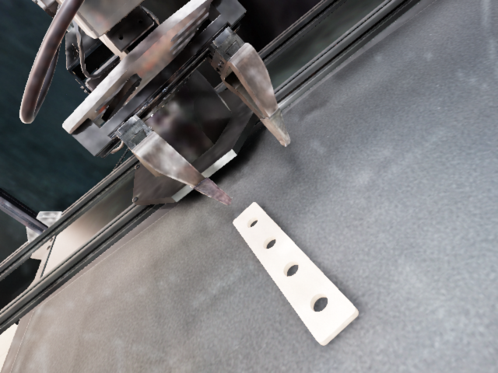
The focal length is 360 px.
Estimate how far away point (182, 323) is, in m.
0.285
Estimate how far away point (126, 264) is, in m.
0.403
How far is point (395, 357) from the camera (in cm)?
17.7
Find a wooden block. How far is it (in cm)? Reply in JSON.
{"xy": [287, 256], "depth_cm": 25.8}
